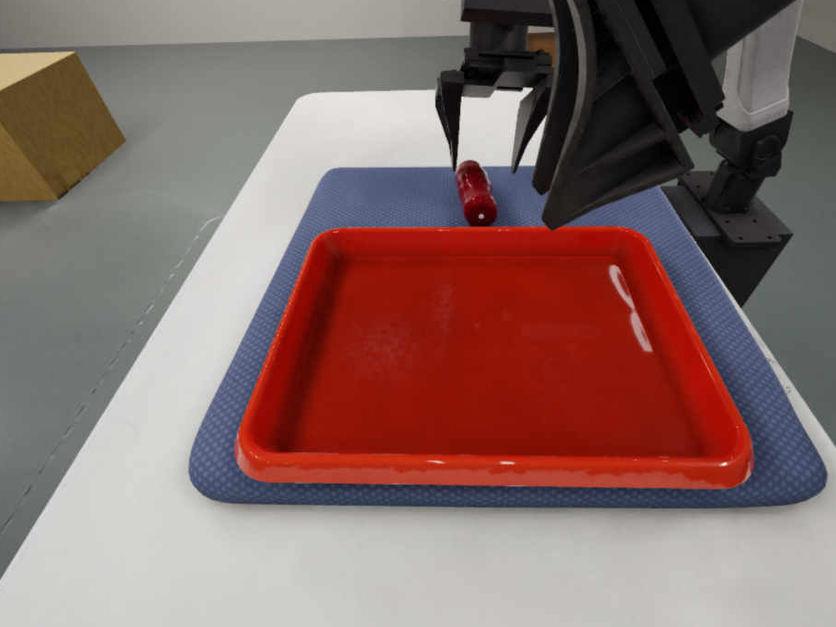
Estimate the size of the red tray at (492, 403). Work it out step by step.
Physical size ≈ 33.5 cm
Edge pixels: (268, 352), (710, 358)
Size in the image = sqrt((710 - 268)^2 + (358 - 352)^2) = 442 px
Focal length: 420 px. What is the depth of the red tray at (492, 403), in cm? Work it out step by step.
Depth = focal length * physical size / size in the image = 420 * 33.5 / 442 = 31.8 cm
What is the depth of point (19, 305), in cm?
153.2
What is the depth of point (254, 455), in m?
0.266
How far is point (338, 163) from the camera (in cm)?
66.7
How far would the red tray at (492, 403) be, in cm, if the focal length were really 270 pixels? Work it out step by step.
Depth = focal length * physical size / size in the image = 270 * 33.5 / 442 = 20.5 cm
